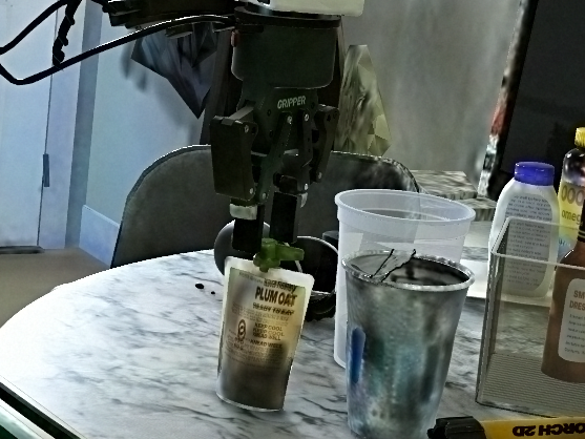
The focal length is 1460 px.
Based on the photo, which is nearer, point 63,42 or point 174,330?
point 63,42

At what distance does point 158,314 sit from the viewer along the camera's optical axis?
131.1cm

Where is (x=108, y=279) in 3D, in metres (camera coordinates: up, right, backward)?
(-0.058, -0.177, -1.402)

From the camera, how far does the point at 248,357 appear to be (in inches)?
43.19

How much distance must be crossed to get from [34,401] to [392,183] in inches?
45.52

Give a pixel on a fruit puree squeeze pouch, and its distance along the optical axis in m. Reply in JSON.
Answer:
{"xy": [256, 285], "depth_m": 1.098}

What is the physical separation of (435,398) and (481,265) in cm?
54.3

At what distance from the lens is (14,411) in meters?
0.89

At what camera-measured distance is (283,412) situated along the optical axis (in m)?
1.11

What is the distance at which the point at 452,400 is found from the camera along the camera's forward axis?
3.856 ft

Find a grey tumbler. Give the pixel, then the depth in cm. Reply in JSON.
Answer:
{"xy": [395, 308], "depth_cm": 103.1}

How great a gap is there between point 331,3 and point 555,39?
149.4 centimetres

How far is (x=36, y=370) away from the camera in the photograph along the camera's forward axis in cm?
113.4

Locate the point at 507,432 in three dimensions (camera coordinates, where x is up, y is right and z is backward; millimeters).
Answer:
(-141, 142, -981)

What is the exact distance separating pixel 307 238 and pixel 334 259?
49 mm

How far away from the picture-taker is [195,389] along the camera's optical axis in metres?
1.13

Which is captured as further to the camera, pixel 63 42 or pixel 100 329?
pixel 100 329

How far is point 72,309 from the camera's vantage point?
1298 mm
